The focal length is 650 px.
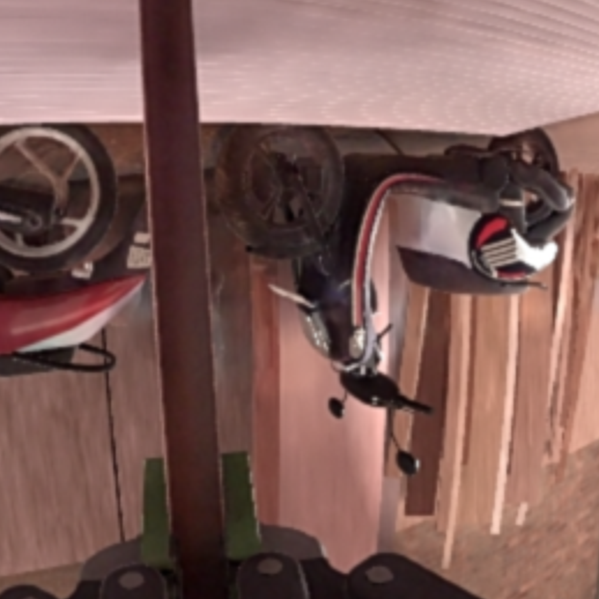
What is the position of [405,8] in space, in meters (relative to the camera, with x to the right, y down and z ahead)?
(0.099, -0.249, 0.521)

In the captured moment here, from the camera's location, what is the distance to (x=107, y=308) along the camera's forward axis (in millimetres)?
1788

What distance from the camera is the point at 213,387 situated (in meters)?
0.122

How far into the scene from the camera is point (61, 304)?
1704 mm

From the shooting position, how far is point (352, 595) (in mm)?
104

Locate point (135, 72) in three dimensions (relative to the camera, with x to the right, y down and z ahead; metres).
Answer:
(-0.162, -0.229, 0.612)

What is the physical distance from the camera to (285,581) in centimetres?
10.7

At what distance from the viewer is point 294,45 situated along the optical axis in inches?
23.37

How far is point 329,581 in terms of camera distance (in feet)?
0.371

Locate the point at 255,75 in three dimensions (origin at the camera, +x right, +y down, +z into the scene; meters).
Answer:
(-0.044, -0.244, 0.678)

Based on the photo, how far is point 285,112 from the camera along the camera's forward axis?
2.841 feet

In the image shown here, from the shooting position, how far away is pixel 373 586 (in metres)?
0.104
